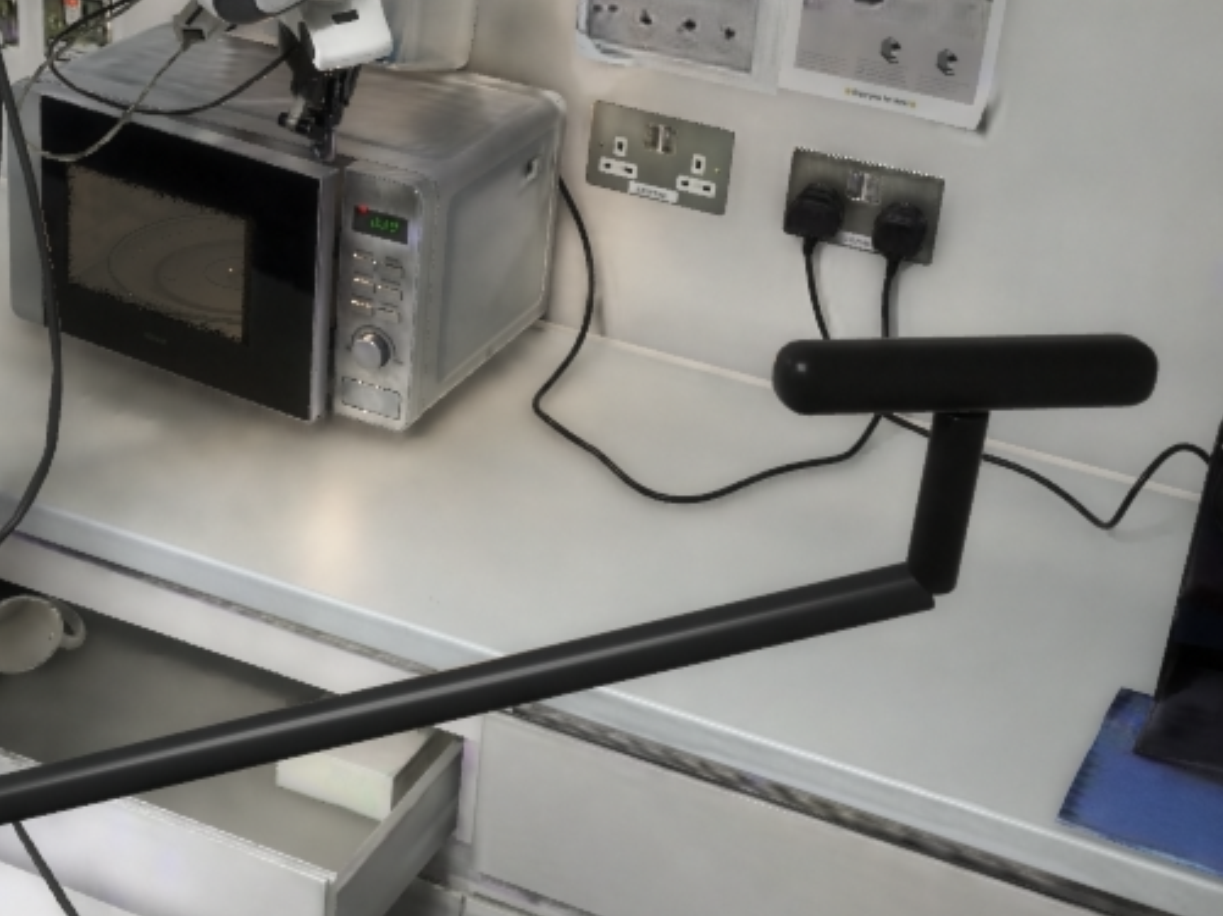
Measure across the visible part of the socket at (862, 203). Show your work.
Actual size ≈ 8.4 cm
Edge pixels: (853, 248), (871, 163)
Size in the image = √((871 − 853)² + (248 − 163)²) = 87 px
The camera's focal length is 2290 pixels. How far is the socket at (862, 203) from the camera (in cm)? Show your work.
Distance = focal length × actual size / size in the image = 2290 × 8.4 / 87 = 221.1 cm
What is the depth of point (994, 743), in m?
1.73
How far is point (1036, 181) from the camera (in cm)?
205.2
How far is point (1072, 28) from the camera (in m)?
1.98
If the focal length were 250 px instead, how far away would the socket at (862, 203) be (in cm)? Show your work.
Distance = focal length × actual size / size in the image = 250 × 8.4 / 87 = 24.1 cm
